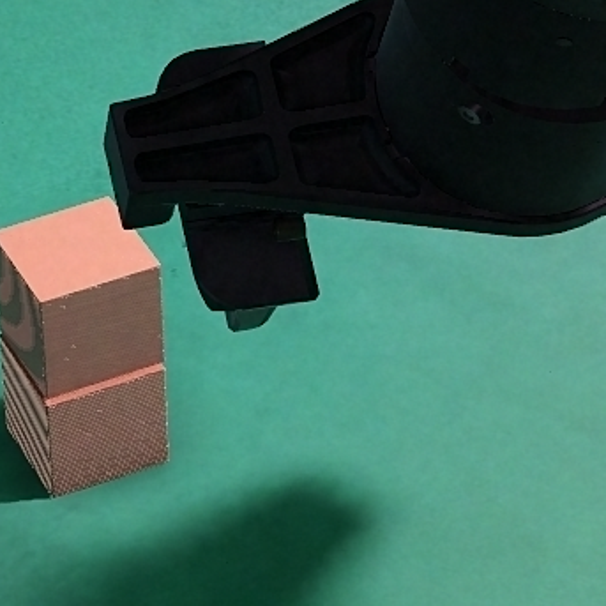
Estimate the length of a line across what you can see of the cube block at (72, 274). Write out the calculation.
Physical size ≈ 4.1 cm
Opposite edges: (54, 213), (105, 381)
Size in the image = √((105 − 54)² + (381 − 213)²) = 176 px
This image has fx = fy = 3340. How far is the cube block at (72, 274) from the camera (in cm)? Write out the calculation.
Depth = focal length × physical size / size in the image = 3340 × 4.1 / 176 = 77.8 cm
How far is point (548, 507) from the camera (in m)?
0.79
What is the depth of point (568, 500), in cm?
78.7
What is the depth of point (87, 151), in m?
0.91
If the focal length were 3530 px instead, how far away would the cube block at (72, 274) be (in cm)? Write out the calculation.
Depth = focal length × physical size / size in the image = 3530 × 4.1 / 176 = 82.2 cm
